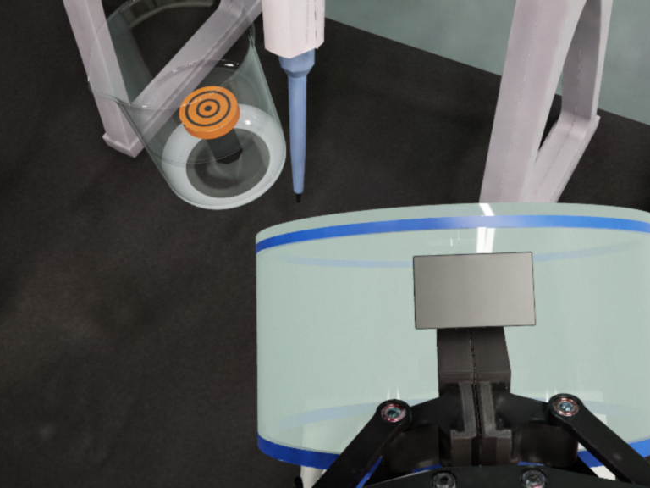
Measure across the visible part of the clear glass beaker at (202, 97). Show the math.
Physical size ≈ 8.3 cm
Edges: (127, 118), (266, 80)
Apparent size = sqrt((266 - 127)^2 + (118 - 80)^2) = 144 px
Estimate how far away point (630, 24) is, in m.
0.807
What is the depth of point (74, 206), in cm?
49.5
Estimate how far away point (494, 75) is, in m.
0.532
